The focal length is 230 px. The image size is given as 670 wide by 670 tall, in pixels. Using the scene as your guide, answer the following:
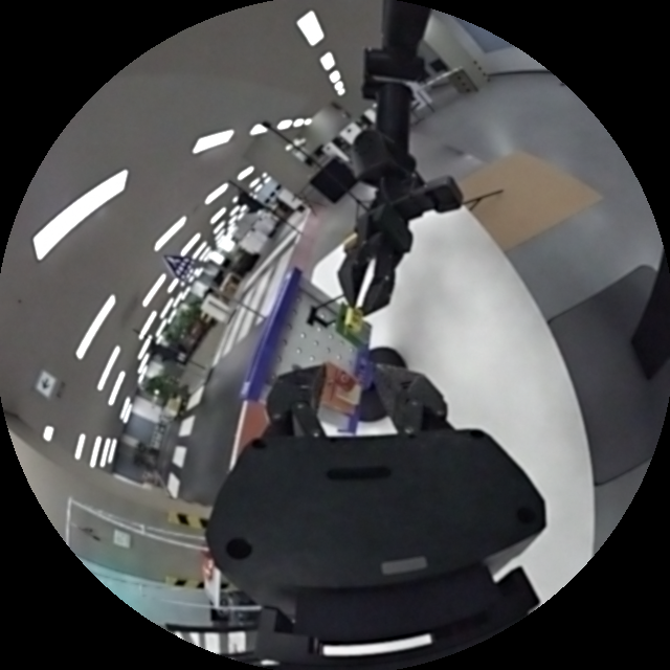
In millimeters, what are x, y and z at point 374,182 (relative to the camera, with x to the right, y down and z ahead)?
(74, -287, 373)

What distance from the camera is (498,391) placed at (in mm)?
254

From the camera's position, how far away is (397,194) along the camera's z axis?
35.1cm

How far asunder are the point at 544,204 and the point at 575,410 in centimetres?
169.5

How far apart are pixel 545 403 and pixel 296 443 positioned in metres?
0.303

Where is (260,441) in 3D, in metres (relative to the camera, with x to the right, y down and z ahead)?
(-0.023, 0.033, 0.065)

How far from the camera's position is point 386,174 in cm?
33.7

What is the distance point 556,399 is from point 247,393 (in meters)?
0.372

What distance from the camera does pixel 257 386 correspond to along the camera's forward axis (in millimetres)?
256

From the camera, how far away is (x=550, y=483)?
14.4 cm

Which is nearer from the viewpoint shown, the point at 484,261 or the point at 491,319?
the point at 491,319

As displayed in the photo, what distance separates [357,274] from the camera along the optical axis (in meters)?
0.278

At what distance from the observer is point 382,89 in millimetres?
283

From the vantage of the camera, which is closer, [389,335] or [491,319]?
[491,319]

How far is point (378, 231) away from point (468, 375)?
0.258m

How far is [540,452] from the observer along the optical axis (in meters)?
0.173

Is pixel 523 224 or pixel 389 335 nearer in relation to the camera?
pixel 389 335
